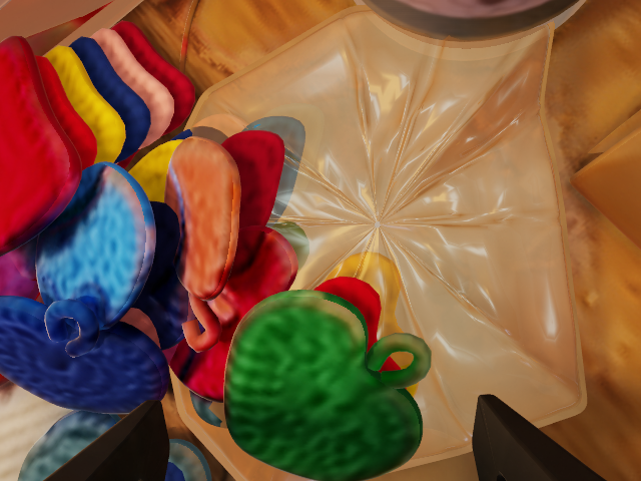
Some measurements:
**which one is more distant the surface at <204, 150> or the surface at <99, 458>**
surface at <204, 150>

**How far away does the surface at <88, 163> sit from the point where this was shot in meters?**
0.114

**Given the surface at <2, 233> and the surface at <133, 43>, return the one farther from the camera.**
surface at <133, 43>

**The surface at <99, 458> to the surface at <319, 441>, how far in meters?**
0.048

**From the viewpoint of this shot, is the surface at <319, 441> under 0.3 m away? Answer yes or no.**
yes

